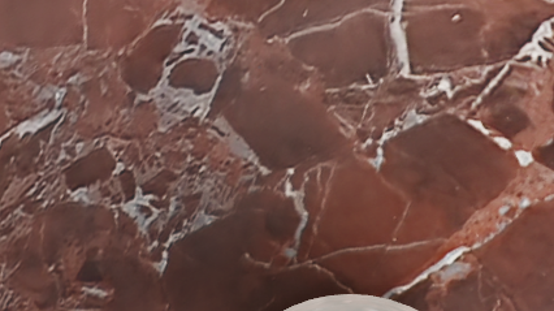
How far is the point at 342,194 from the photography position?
18.5 cm

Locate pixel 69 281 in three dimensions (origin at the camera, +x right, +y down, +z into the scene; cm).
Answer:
(-7.5, 4.7, 19.6)

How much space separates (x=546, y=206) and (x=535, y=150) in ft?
0.070

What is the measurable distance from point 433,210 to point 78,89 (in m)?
0.150

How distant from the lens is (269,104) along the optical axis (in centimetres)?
19.9

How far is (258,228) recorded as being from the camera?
0.617 ft

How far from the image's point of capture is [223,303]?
0.603 feet

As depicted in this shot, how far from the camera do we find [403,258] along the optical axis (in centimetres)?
17.6

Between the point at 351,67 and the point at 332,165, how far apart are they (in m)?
0.041

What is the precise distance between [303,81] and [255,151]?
0.034 m

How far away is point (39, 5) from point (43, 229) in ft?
0.314

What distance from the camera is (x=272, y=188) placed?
0.625 ft

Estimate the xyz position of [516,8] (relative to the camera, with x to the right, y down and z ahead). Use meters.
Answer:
(0.098, -0.059, 0.191)

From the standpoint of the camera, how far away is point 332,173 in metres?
0.188

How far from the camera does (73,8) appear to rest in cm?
22.3

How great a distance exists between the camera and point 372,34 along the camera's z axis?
0.198 m

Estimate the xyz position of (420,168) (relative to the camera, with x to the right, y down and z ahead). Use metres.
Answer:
(0.055, 0.005, 0.183)
